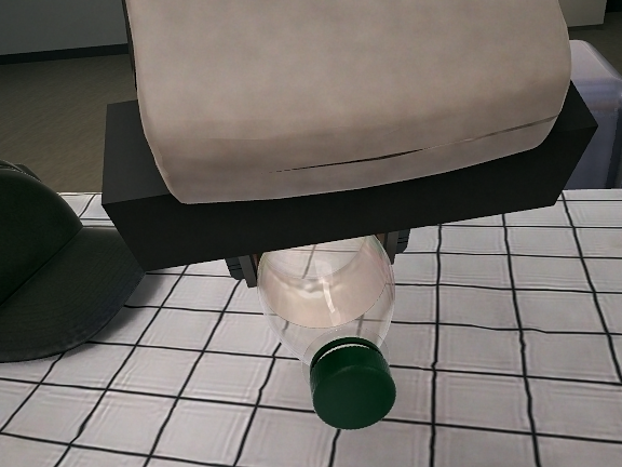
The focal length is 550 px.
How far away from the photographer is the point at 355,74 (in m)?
0.076

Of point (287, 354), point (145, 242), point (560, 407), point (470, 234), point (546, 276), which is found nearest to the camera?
point (145, 242)

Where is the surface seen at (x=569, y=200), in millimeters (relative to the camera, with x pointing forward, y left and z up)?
(444, -207, 26)

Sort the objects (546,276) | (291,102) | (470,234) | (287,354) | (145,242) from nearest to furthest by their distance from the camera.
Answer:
(291,102) < (145,242) < (287,354) < (546,276) < (470,234)

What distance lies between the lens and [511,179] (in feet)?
0.362

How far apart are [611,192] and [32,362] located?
0.446m

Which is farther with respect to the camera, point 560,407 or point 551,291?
point 551,291

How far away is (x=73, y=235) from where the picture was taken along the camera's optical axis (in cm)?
42.0

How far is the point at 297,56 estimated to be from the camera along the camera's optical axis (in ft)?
0.253

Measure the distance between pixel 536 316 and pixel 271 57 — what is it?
0.309m

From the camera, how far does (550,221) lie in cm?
42.5

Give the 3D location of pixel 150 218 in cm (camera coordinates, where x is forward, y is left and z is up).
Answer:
(10.2, 3.0, 0.3)

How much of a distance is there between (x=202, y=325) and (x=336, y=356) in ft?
0.657

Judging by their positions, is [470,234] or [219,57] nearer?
[219,57]

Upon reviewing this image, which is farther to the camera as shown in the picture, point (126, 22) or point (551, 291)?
point (551, 291)

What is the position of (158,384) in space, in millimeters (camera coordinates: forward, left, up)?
(326, 91, -90)

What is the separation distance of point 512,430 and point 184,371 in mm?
187

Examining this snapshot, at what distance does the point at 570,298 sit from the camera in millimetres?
350

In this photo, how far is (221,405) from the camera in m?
0.308

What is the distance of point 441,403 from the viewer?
11.52 inches

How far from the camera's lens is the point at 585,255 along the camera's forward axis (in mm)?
385

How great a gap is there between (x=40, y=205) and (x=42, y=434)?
0.168m

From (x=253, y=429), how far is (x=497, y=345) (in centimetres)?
14.8
